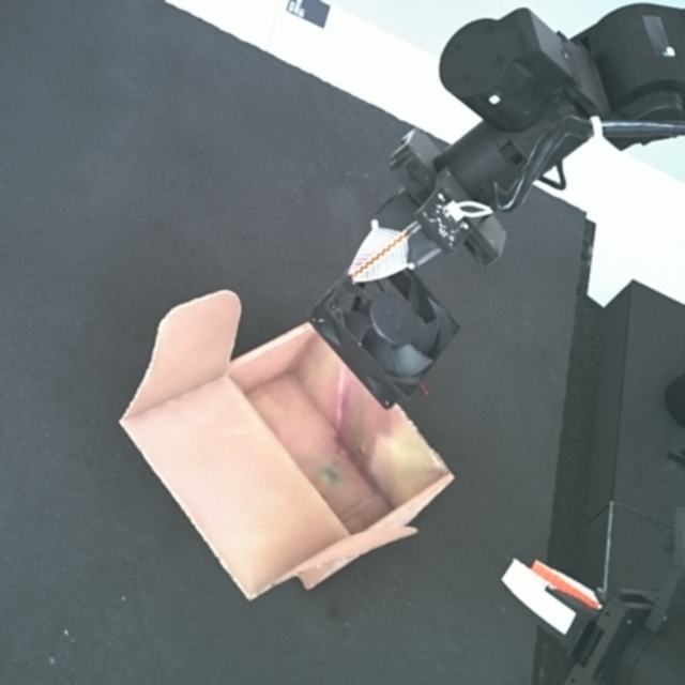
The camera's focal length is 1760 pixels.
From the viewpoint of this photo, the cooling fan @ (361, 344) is 1.3 m away.
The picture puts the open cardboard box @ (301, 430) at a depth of 1.5 m.
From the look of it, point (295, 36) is 1.8 m from the camera.
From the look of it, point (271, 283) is 1.6 m from the camera.
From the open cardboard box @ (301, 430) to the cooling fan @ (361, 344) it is 0.2 m.
